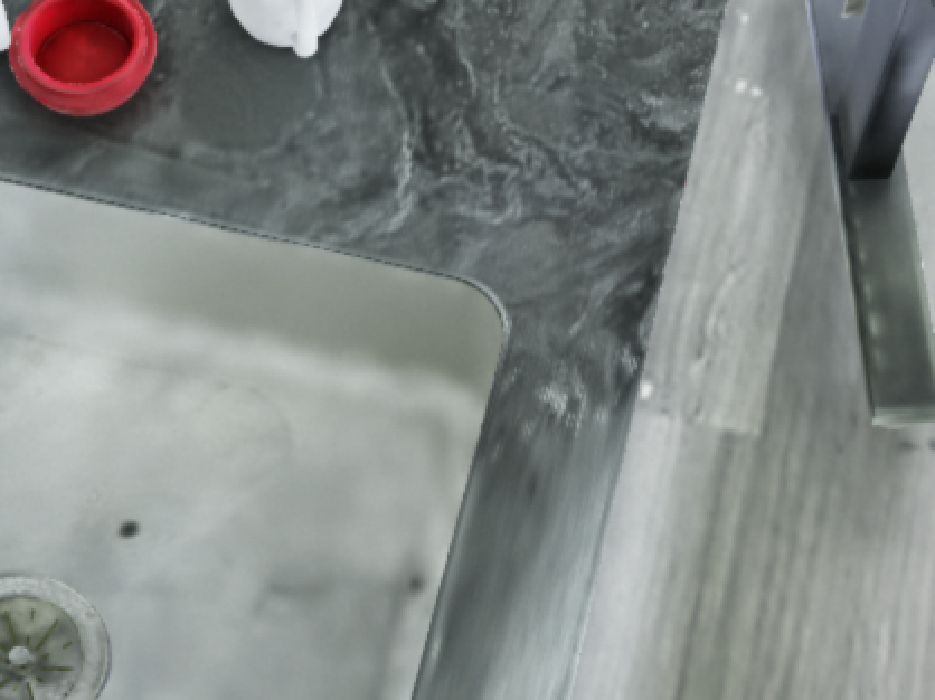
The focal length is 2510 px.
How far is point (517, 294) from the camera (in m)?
1.585
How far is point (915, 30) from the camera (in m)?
2.275
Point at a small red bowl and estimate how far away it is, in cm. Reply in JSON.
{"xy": [61, 65], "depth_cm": 167.8}
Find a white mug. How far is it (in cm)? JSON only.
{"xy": [285, 5], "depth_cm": 163.5}
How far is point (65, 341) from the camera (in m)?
1.748
